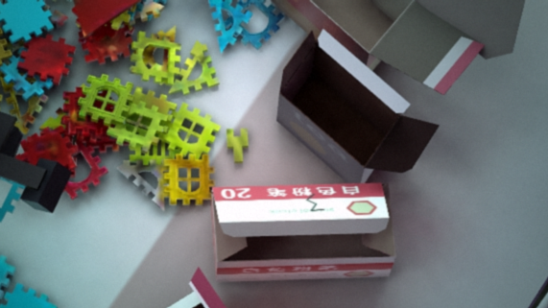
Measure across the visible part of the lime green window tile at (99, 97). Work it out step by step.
Real size ≈ 5.2 cm
Edges: (82, 92), (130, 108)
Size in pixels = √((130 − 82)² + (108 − 92)²) = 51 px
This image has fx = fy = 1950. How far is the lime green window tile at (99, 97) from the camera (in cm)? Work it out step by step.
Depth = focal length × real size ÷ size in pixels = 1950 × 5.2 ÷ 51 = 198.8 cm
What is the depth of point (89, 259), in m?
1.94
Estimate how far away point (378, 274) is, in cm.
193.8
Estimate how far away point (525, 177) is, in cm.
198.5
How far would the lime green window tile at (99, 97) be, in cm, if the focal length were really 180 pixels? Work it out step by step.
Depth = focal length × real size ÷ size in pixels = 180 × 5.2 ÷ 51 = 18.4 cm
